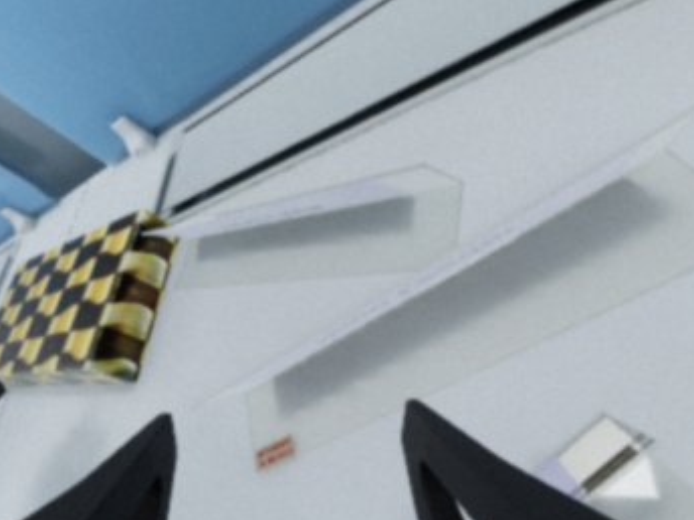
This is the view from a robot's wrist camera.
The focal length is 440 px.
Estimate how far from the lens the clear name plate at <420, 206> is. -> about 26.5 cm
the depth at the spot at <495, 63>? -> about 28.7 cm
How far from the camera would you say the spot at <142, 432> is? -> about 9.0 cm
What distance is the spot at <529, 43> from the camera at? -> about 27.9 cm
